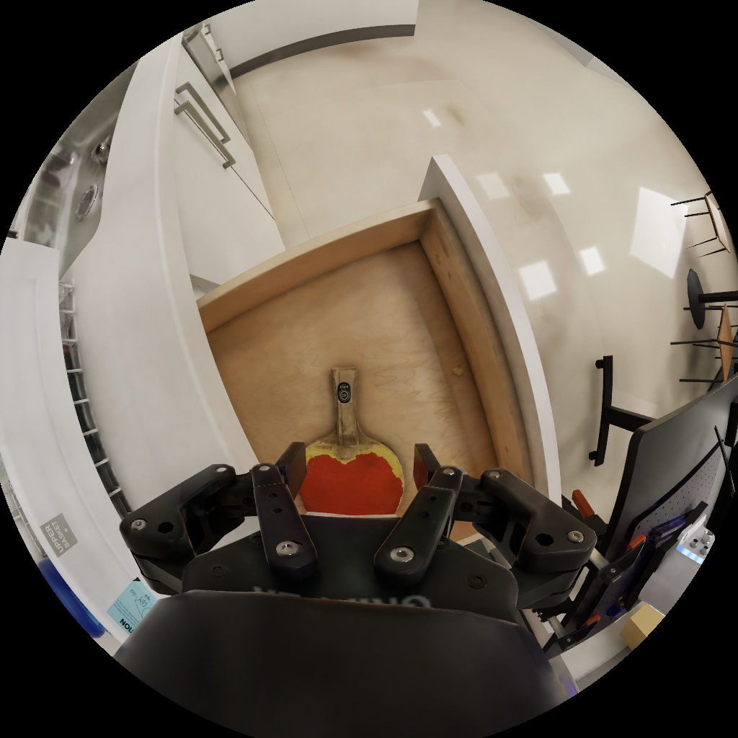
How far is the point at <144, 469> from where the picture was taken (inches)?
7.3 in.
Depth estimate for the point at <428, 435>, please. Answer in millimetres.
I'd estimate 346 mm.
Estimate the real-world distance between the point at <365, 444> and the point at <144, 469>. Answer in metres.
My estimate is 0.266 m.
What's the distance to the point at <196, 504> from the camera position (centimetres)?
The camera is 7.2 cm from the point at <196, 504>.
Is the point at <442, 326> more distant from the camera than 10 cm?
Yes
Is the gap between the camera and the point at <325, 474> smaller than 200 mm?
No
